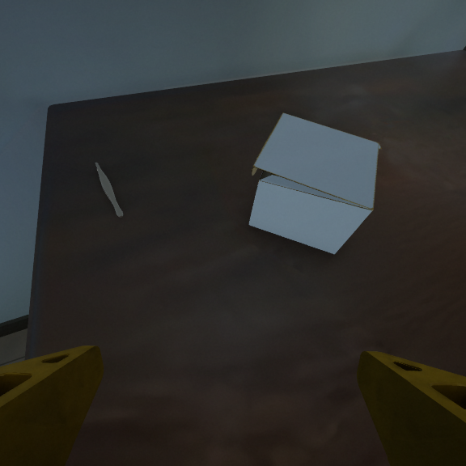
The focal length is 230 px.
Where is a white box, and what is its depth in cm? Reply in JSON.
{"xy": [330, 206], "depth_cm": 18.6}
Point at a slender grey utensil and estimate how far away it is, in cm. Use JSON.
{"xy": [102, 177], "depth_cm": 26.4}
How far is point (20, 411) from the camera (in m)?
0.055
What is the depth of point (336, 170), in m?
0.197
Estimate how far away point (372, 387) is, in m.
0.077
